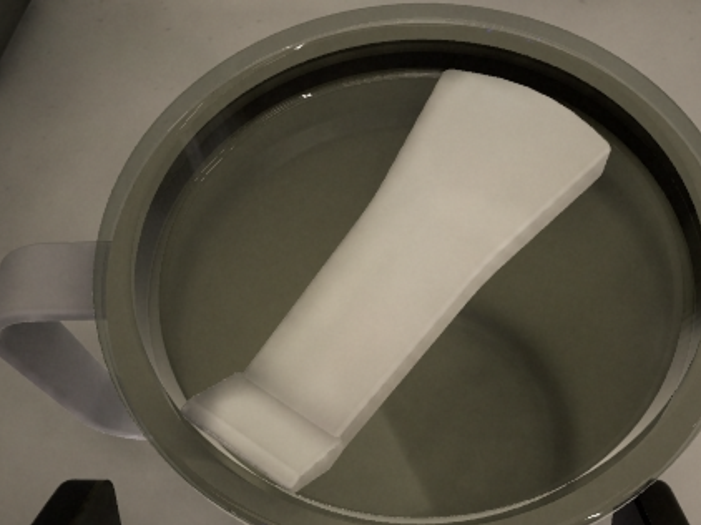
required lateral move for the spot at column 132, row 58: left
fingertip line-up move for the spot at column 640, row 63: right: 0.090 m and up: 0.058 m
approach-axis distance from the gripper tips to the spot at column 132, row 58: 0.172 m
